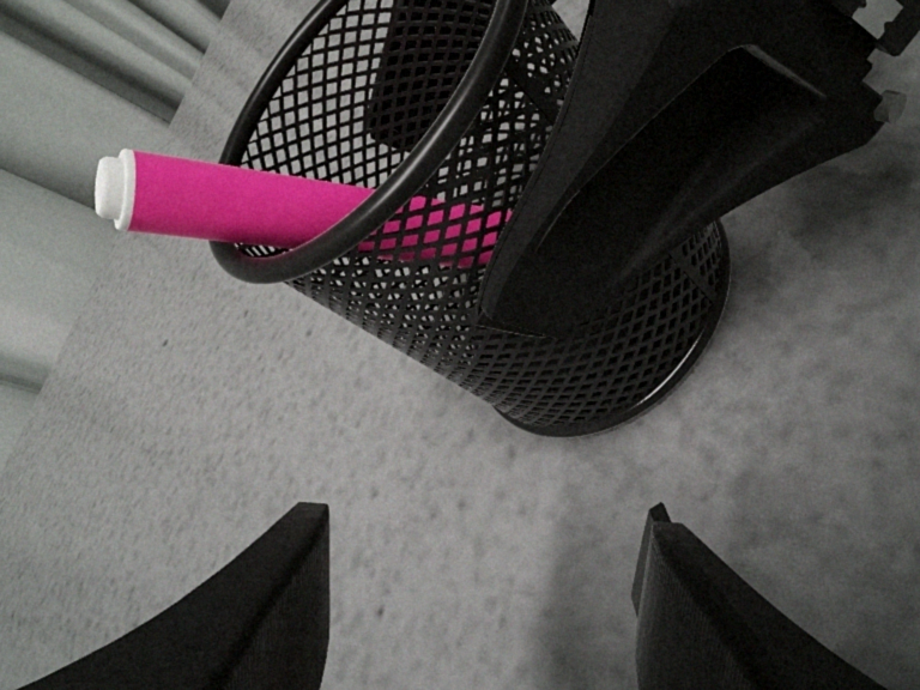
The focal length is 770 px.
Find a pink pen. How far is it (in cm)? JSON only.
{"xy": [295, 205], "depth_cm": 15.9}
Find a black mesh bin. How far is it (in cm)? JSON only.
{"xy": [641, 356], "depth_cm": 18.3}
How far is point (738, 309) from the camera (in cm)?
19.2
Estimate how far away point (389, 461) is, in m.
0.25
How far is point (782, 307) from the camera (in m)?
0.18
